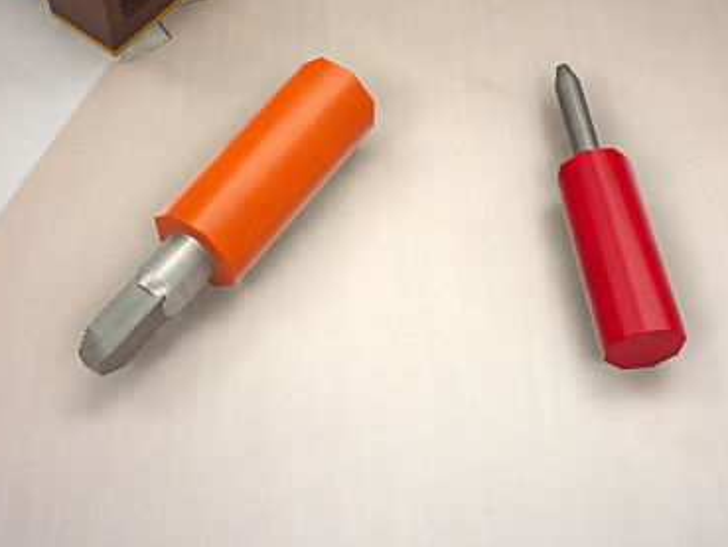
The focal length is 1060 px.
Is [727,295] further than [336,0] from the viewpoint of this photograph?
No

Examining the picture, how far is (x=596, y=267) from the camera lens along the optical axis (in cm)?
18.1

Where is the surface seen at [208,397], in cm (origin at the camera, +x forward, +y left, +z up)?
(17.9, 2.6, -2.1)

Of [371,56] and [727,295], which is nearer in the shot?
[727,295]

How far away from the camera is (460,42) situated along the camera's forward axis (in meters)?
0.22

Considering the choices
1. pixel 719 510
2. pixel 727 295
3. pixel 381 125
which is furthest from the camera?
pixel 381 125

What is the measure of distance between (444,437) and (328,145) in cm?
5.6

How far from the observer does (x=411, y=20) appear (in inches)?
8.94

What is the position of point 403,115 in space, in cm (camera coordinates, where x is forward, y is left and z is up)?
(21.3, -0.8, 3.2)

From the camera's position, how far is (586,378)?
18.2 centimetres

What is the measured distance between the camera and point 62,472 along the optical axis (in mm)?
172

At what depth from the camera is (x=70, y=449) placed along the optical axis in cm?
17.4

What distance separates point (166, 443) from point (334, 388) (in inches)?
1.15

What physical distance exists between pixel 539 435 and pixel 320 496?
3.7cm

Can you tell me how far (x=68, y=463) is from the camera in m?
0.17

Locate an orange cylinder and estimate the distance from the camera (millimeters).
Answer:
(212, 224), 177 millimeters

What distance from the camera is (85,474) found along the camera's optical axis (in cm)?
17.2
